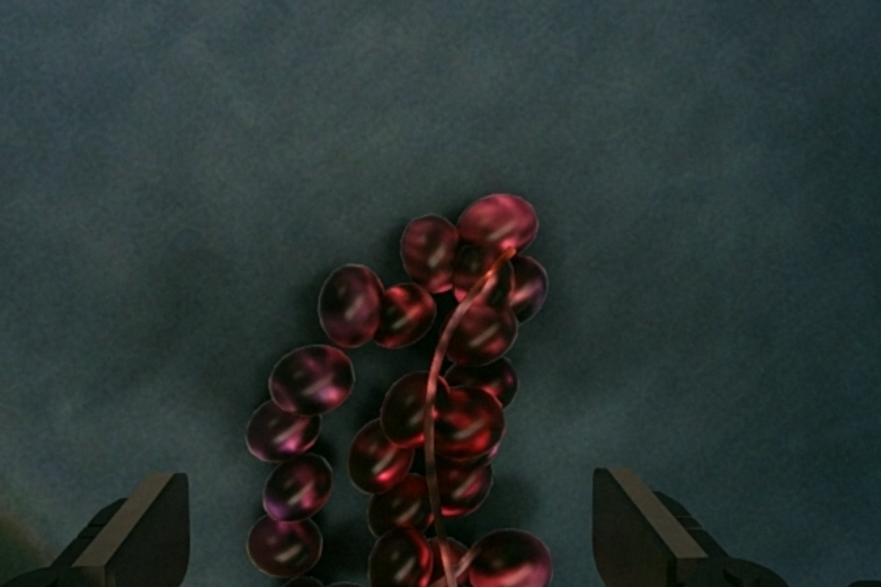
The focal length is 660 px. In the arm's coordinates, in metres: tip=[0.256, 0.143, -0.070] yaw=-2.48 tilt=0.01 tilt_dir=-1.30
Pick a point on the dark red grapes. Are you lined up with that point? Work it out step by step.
Dark red grapes: at (483, 388)
Going straight down, the gripper lands at: (391, 468)
Gap right in the picture ~ 0.023 m
Gap up in the picture ~ 0.019 m
Picture right, in the arm's axes = (cos(yaw), sin(yaw)) = (cos(-2.48), sin(-2.48)) = (-0.789, -0.614)
Picture up, in the arm's axes = (-sin(yaw), cos(yaw)) = (0.614, -0.789)
Move = gap right * picture right + gap up * picture up = 0.023 * (-0.789, -0.614) + 0.019 * (0.614, -0.789) = (-0.006, -0.029) m
Goal = tip + move = (0.256, 0.143) + (-0.006, -0.029) = (0.250, 0.114) m
Distance to move = sqrt((-0.006)**2 + (-0.029)**2) = 0.030 m
Lined up (within 0.02 m)? 0.030 >= 0.02, so no
